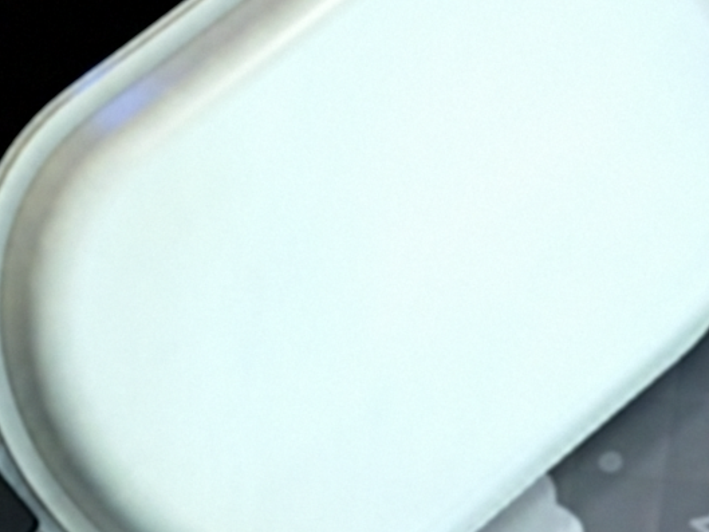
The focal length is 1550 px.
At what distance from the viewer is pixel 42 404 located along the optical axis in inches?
19.21

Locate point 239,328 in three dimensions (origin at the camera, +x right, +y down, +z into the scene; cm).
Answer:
(-3.7, 2.0, 49.3)

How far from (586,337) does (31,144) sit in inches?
7.77

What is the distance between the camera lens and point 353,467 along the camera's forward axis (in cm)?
50.5

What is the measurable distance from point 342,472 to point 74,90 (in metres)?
0.158

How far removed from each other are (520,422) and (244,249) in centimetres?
11.2

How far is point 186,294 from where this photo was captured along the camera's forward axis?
0.488m

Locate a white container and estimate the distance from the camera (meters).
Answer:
(199, 383), 0.489 meters

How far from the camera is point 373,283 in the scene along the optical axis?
50.5 cm

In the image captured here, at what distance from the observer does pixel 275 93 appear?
19.46 inches

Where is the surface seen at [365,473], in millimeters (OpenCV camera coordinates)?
(4, 68, 506)

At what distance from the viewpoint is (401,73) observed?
19.91 inches

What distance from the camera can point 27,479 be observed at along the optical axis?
1.687 ft

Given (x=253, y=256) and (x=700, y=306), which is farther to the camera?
(x=700, y=306)

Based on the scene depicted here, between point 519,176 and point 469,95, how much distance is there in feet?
0.104

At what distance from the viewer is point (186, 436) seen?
489 mm
